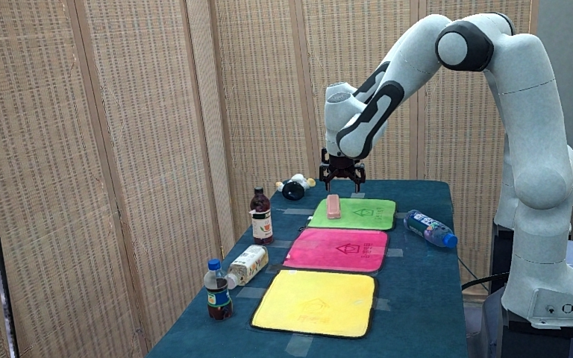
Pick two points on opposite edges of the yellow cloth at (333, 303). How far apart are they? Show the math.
Actual size ≈ 40.6 cm
Edges: (238, 293), (390, 310)
Apparent size = √((390 - 238)² + (310 - 293)²) = 153 px
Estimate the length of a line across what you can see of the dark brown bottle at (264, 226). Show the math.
Actual size ≈ 17.2 cm
Edges: (250, 202), (277, 247)
Apparent size = √((277 - 250)² + (247 - 202)²) = 52 px
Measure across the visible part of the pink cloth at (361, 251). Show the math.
Actual size ≈ 35.4 cm
Edges: (291, 244), (402, 256)
Apparent size = √((402 - 291)² + (256 - 244)²) = 112 px
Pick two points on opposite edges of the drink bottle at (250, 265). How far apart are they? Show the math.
Actual size ≈ 6.9 cm
Edges: (241, 255), (257, 272)
Apparent size = √((257 - 241)² + (272 - 255)²) = 23 px
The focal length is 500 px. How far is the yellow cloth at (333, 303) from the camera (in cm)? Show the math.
Distance = focal length × actual size / apparent size = 500 × 40.6 / 153 = 132.7 cm
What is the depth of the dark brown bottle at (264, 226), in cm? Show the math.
Distance = focal length × actual size / apparent size = 500 × 17.2 / 52 = 165.4 cm
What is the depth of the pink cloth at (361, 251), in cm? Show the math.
Distance = focal length × actual size / apparent size = 500 × 35.4 / 112 = 158.0 cm
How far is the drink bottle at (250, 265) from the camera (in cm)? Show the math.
Distance = focal length × actual size / apparent size = 500 × 6.9 / 23 = 150.0 cm
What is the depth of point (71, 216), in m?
1.668
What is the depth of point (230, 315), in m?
1.266
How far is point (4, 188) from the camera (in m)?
1.443
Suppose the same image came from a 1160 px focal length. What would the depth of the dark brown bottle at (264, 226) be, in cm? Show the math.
Distance = focal length × actual size / apparent size = 1160 × 17.2 / 52 = 383.7 cm
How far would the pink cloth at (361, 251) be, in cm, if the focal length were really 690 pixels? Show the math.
Distance = focal length × actual size / apparent size = 690 × 35.4 / 112 = 218.1 cm
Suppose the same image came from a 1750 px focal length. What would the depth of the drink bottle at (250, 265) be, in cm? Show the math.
Distance = focal length × actual size / apparent size = 1750 × 6.9 / 23 = 525.0 cm
